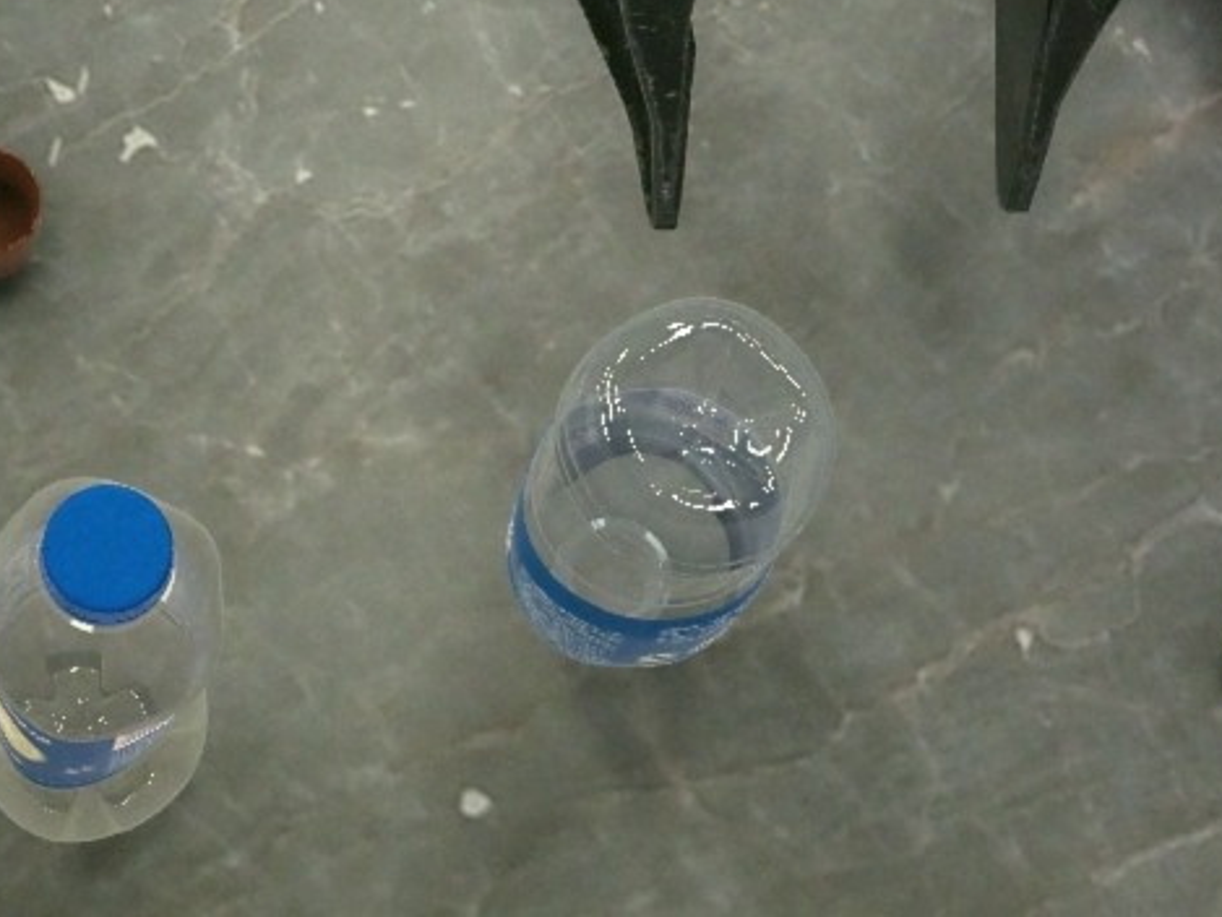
Input: Measure the width of the blue bottle cap at pixel [100, 537] from the image. Reply in plain English.
Output: Width-wise, the blue bottle cap at pixel [100, 537] comes in at 30 mm.
Input: How distant is the blue bottle cap at pixel [100, 537] from the clear bottle at pixel [603, 496]? Reply in plain English.
Output: As the crow flies, the clear bottle at pixel [603, 496] to the blue bottle cap at pixel [100, 537] is 122 mm.
